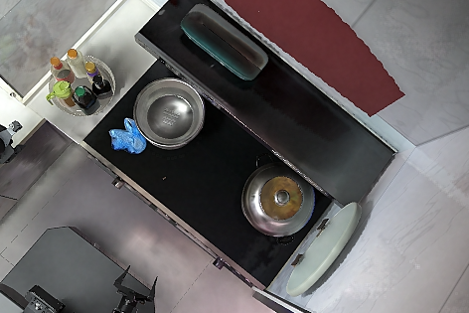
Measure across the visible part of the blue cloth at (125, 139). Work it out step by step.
Physical span ≈ 11.2 cm
Edges: (119, 129), (135, 153)
Span in the image = √((135 - 119)² + (153 - 129)²) = 29 px
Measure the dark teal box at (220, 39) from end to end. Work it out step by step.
Physical span ≈ 28.9 cm
Edges: (187, 13), (261, 71)
Span in the image = √((261 - 187)² + (71 - 13)²) = 94 px
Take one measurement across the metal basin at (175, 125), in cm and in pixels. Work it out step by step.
Physical span ≈ 25.8 cm
Edges: (144, 88), (194, 138)
Span in the image = √((194 - 144)² + (138 - 88)²) = 71 px
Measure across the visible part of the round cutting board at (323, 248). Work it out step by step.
Physical span ≈ 32.6 cm
Edges: (290, 295), (357, 203)
Span in the image = √((357 - 290)² + (295 - 203)²) = 114 px
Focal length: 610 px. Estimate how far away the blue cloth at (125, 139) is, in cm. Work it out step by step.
Distance from the camera = focal length · physical span / span in the image = 610 · 11.2 / 29 = 235.6 cm
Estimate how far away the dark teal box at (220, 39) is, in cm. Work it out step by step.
Distance from the camera = focal length · physical span / span in the image = 610 · 28.9 / 94 = 187.5 cm
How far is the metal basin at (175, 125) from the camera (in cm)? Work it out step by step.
Distance from the camera = focal length · physical span / span in the image = 610 · 25.8 / 71 = 221.7 cm
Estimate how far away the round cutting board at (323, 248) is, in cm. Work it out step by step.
Distance from the camera = focal length · physical span / span in the image = 610 · 32.6 / 114 = 174.4 cm
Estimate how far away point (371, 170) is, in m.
1.991
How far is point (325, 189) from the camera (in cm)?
194.6
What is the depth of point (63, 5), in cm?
198.3
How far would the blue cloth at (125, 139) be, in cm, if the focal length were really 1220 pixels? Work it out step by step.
Distance from the camera = focal length · physical span / span in the image = 1220 · 11.2 / 29 = 471.2 cm
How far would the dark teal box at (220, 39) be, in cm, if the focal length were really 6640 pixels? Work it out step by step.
Distance from the camera = focal length · physical span / span in the image = 6640 · 28.9 / 94 = 2041.4 cm
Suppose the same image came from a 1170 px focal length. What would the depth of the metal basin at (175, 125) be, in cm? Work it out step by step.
Distance from the camera = focal length · physical span / span in the image = 1170 · 25.8 / 71 = 425.2 cm
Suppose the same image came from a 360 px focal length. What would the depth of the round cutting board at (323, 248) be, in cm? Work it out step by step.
Distance from the camera = focal length · physical span / span in the image = 360 · 32.6 / 114 = 102.9 cm
